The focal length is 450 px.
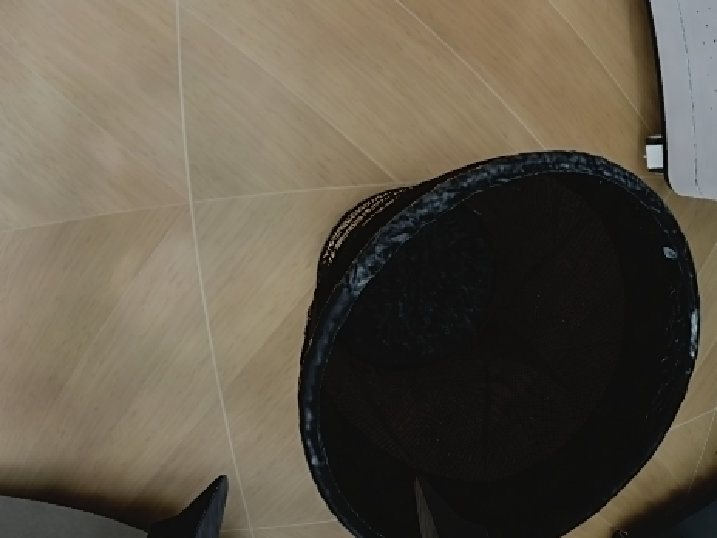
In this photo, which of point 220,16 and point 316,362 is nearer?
point 316,362

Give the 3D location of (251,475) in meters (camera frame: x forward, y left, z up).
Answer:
(0.474, 0.122, -0.239)

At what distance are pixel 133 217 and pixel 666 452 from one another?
0.859 m

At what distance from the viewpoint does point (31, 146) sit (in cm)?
35.8

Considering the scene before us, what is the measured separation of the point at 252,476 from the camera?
1.556ft

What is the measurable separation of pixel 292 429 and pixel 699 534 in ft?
2.615

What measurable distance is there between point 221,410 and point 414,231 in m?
0.366

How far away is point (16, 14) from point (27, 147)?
15.1cm

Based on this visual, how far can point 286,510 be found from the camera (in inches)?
19.40

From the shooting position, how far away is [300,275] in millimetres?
436

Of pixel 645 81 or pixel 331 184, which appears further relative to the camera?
pixel 645 81

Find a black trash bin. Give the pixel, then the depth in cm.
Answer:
[546,390], 33.3 cm

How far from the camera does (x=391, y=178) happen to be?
431 millimetres

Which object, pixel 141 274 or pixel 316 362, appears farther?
pixel 141 274

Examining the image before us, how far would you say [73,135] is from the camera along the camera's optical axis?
14.40 inches

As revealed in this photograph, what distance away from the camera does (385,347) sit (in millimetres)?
447

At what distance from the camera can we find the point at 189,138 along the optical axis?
0.389 m

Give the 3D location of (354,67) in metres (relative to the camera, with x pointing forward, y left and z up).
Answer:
(0.402, 0.002, 0.193)
